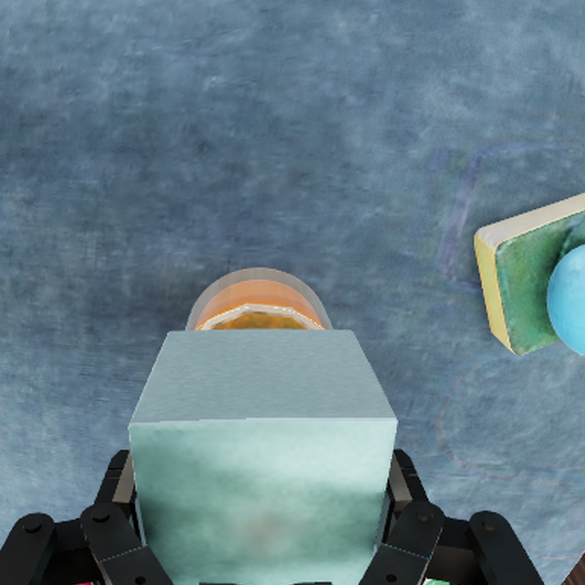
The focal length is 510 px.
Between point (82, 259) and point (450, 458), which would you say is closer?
point (82, 259)

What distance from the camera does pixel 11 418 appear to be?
29.5 centimetres

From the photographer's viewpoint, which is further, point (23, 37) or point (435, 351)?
point (435, 351)

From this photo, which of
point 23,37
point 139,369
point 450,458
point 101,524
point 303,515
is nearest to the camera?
point 101,524

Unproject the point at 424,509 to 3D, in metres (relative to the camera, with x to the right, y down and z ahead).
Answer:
(0.036, 0.057, 0.123)

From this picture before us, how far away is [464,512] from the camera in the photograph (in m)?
0.349

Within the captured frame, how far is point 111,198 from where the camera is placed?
0.852 ft

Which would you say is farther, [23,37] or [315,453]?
[23,37]

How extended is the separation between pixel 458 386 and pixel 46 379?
0.264 meters

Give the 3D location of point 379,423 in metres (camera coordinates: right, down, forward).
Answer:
(0.023, 0.034, 0.127)

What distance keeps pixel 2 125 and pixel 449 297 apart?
0.275 meters

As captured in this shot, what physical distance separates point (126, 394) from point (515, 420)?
264mm

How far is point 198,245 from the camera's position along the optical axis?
272 millimetres

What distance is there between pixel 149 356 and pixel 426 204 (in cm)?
18.2

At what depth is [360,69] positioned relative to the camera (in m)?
0.250

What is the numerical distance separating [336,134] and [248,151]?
1.85 inches

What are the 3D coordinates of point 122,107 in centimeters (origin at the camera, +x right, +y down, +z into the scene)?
(-8.7, -10.0, 24.5)

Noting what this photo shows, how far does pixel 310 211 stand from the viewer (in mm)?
272

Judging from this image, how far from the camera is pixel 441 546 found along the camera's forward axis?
0.118m

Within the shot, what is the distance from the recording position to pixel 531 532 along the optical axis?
0.365 metres

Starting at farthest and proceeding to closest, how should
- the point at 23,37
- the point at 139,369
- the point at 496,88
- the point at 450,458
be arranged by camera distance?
the point at 450,458 → the point at 139,369 → the point at 496,88 → the point at 23,37

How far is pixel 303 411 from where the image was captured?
0.426 feet

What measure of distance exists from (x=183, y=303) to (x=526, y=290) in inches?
7.61
